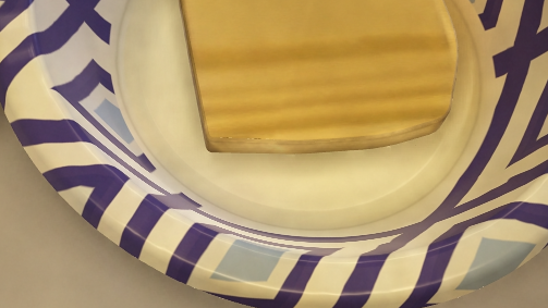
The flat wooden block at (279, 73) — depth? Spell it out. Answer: two hundred four millimetres
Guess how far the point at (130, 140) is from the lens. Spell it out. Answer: one hundred ninety-two millimetres
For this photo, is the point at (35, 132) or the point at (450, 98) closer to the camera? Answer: the point at (35, 132)
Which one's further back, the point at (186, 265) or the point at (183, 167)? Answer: the point at (183, 167)
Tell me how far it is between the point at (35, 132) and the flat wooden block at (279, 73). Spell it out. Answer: sixty-eight millimetres
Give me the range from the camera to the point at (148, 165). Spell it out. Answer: one hundred eighty-nine millimetres
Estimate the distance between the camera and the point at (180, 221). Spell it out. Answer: one hundred fifty-six millimetres
